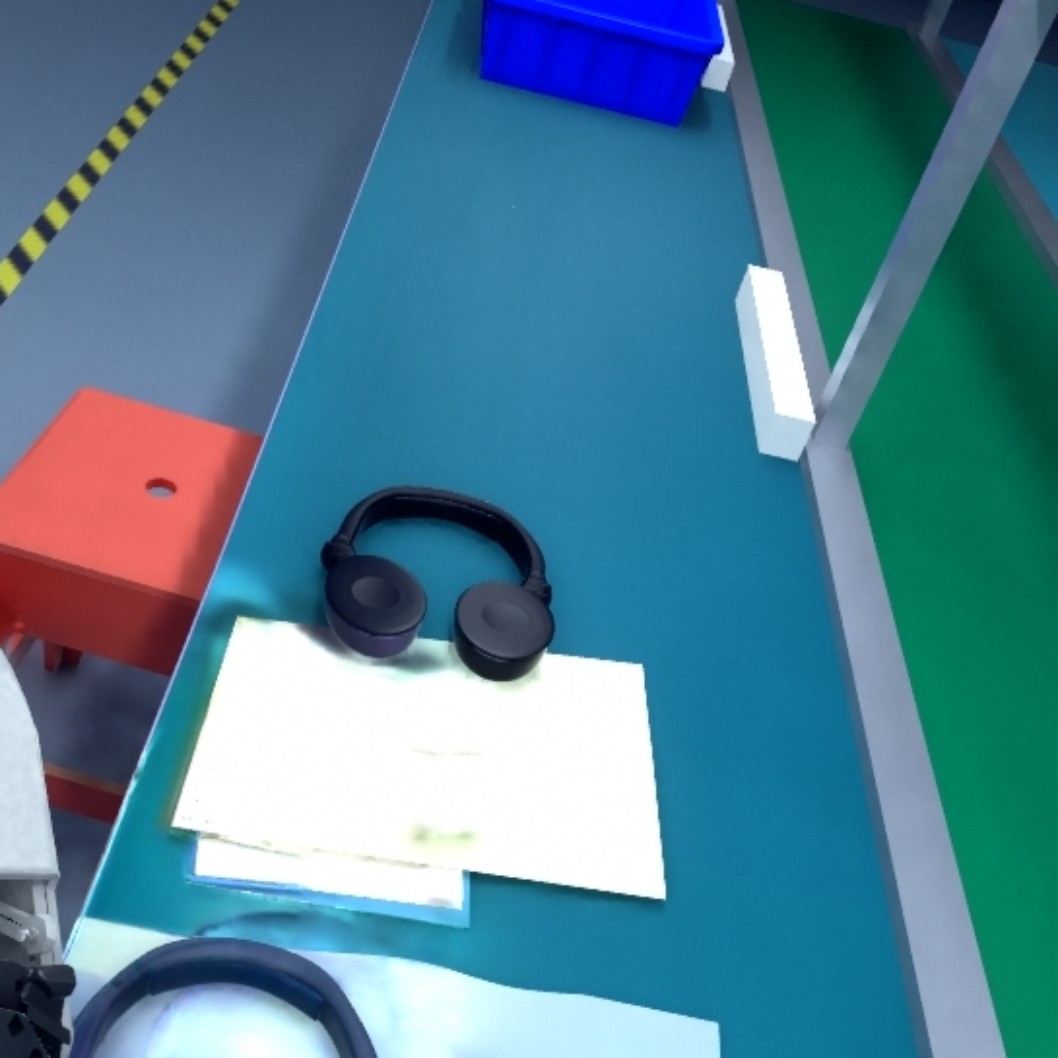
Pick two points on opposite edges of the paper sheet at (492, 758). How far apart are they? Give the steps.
Actual size ≈ 28.2 cm
Endpoints: (205, 718), (654, 782)
Apparent size = √((654 − 205)² + (782 − 718)²) = 454 px
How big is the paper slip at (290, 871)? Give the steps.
Actual size ≈ 15.5 cm
Endpoints: (192, 855), (469, 900)
Apparent size = √((469 − 192)² + (900 − 855)²) = 281 px
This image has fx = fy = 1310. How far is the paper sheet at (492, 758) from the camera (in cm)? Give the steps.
Distance from the camera = focal length × actual size / apparent size = 1310 × 28.2 / 454 = 81.4 cm
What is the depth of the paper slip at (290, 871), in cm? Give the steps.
Distance from the camera = focal length × actual size / apparent size = 1310 × 15.5 / 281 = 72.3 cm
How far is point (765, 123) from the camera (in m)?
1.83
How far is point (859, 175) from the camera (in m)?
1.79
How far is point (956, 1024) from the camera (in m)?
0.72
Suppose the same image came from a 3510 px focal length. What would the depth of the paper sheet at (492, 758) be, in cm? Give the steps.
Distance from the camera = focal length × actual size / apparent size = 3510 × 28.2 / 454 = 218.0 cm
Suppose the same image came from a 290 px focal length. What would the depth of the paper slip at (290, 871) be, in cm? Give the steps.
Distance from the camera = focal length × actual size / apparent size = 290 × 15.5 / 281 = 16.0 cm
